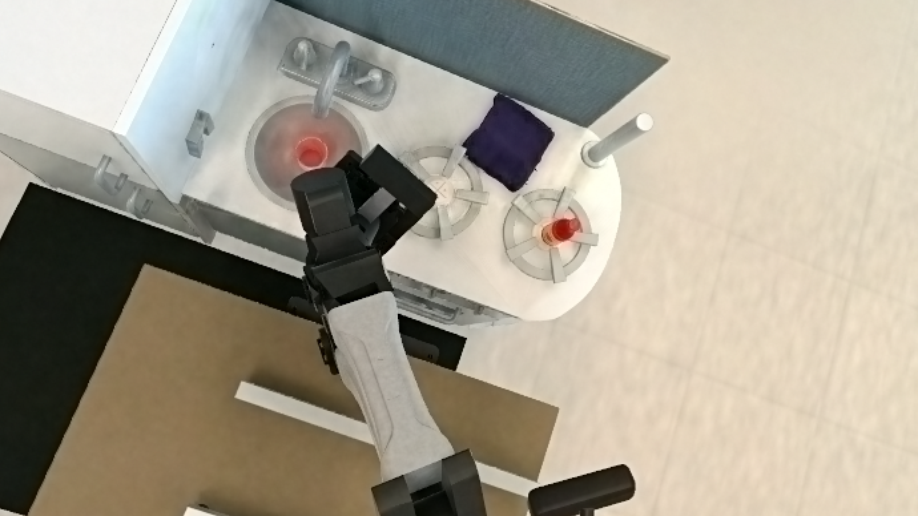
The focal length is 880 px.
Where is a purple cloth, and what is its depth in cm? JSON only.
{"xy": [512, 162], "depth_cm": 126.3}
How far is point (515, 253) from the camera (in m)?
1.222
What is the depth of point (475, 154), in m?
1.250
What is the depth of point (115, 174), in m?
1.082
